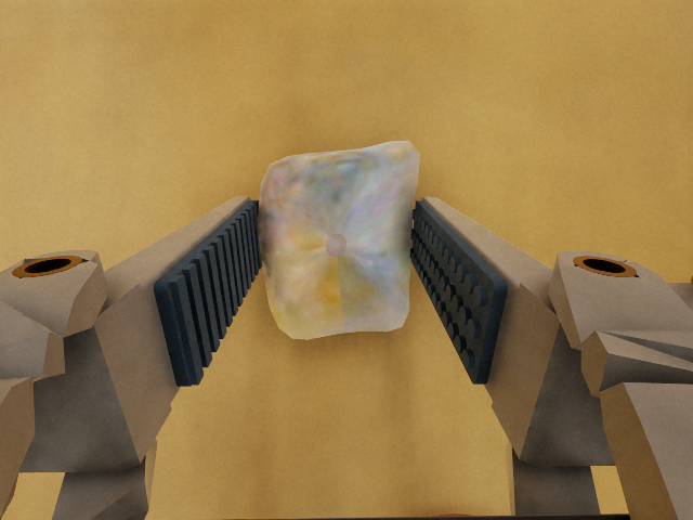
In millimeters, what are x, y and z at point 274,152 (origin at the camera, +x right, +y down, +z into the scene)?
(-31, -46, 143)

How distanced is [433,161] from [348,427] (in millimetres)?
115

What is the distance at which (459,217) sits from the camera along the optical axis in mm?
77

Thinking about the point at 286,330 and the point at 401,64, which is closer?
the point at 286,330

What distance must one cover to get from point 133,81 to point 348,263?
5.16 inches

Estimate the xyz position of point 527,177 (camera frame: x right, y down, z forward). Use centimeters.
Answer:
(7.7, -3.5, 14.2)

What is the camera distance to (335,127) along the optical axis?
0.14 m

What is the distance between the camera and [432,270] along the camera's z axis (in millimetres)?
76

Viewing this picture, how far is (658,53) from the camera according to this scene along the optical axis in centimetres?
14.5

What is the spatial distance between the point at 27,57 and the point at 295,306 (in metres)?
0.17

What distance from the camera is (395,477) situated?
0.13m

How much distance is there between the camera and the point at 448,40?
5.74 inches

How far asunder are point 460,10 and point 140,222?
0.17 m

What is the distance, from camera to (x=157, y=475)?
13.4 cm

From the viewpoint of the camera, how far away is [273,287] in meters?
0.10

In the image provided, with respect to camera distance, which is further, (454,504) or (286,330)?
(454,504)
